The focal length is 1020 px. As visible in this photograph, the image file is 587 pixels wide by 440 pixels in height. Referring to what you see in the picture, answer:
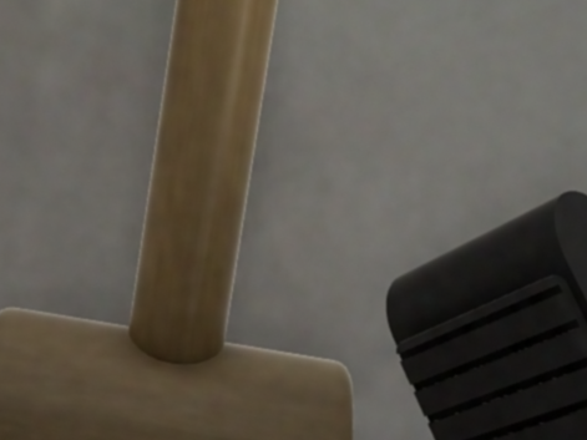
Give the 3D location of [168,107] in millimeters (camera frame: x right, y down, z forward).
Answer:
(-15, -13, 118)

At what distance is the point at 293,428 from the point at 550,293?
3.6 cm

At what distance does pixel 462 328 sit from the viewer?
10.5 cm

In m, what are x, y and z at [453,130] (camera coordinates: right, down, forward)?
(0.027, -0.015, 0.177)

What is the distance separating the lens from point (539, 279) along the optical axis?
0.329 ft

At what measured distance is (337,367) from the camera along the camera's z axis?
128 millimetres

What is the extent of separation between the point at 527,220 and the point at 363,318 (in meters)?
0.08

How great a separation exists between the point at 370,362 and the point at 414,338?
7.7 cm

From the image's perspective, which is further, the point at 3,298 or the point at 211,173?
the point at 3,298

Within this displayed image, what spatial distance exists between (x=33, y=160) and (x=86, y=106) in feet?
0.04

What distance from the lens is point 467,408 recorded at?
0.349ft

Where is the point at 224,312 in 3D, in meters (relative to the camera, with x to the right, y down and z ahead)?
(-0.008, 0.011, 0.124)

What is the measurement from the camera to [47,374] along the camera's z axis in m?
0.12

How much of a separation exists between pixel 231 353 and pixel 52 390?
2.2 centimetres

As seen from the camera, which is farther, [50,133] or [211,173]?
[50,133]

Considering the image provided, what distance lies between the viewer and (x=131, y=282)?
0.18 metres

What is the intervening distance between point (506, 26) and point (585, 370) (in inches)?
3.60

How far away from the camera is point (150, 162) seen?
17.5 centimetres

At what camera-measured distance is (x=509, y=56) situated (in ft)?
0.57

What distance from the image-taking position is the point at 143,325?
122 millimetres
